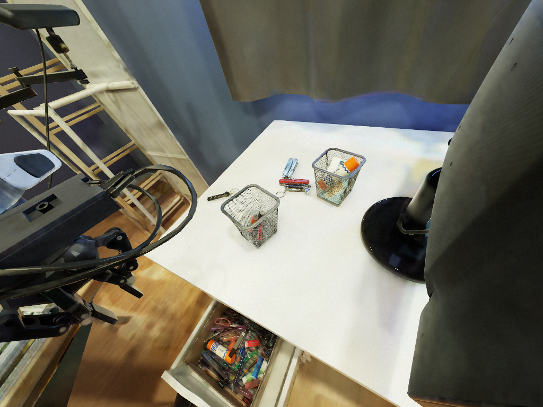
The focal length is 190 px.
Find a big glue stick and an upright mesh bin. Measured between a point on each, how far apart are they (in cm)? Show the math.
Big glue stick: at (215, 348), depth ~ 59.5 cm
Upright mesh bin: at (349, 191), depth ~ 47.9 cm
Offset in the image plane ~ 61.4 cm
Depth offset = 59.5 - 47.9 = 11.6 cm
Straight-line distance = sqrt(offset in the image plane**2 + depth offset**2) = sqrt(61.4**2 + 11.6**2) = 62.5 cm
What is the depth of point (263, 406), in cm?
53.9
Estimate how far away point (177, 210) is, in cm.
165.2
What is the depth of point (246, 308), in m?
0.359
